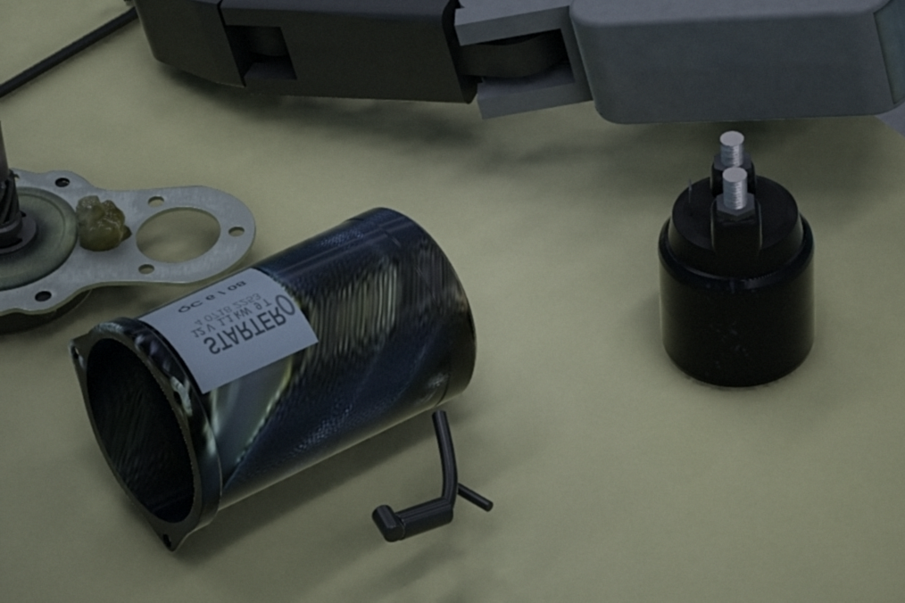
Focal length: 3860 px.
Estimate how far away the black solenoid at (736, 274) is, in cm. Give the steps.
Physical size ≈ 8.6 cm
Edges: (734, 132), (738, 387)
Size in pixels = √((738 - 734)² + (387 - 132)²) = 255 px
Distance = focal length · physical size / size in pixels = 3860 · 8.6 / 255 = 130.2 cm
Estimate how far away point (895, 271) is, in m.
1.327
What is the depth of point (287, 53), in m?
1.390
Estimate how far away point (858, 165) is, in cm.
137.4
